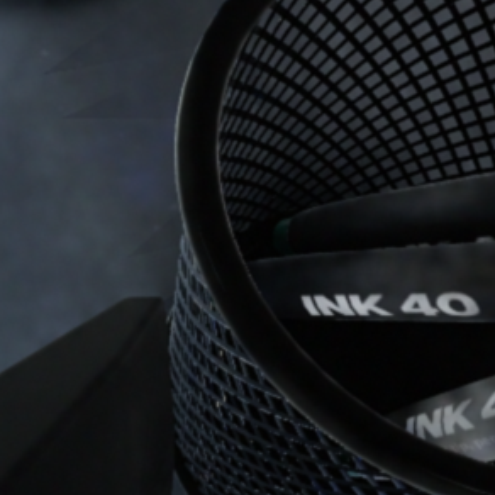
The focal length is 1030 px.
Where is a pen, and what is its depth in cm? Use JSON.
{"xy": [492, 265], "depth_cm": 14.9}
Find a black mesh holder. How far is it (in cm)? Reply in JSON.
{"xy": [307, 383], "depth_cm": 10.9}
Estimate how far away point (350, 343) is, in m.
0.21
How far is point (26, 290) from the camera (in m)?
0.21
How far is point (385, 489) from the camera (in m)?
0.12
